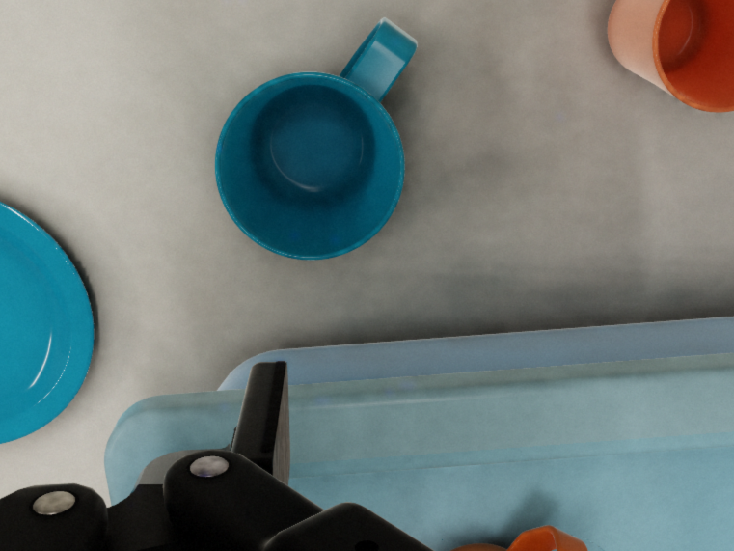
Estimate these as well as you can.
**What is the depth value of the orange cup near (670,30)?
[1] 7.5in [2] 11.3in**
2

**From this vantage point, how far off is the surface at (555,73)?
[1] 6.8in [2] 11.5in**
2

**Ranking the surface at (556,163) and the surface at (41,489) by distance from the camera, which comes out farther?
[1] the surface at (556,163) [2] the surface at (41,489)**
1

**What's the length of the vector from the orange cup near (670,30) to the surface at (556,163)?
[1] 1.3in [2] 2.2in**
2

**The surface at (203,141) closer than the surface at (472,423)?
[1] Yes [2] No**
2

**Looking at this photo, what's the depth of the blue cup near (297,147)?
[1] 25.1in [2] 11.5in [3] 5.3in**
2

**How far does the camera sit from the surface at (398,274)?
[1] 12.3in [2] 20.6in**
1

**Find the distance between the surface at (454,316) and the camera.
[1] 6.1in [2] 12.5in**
2

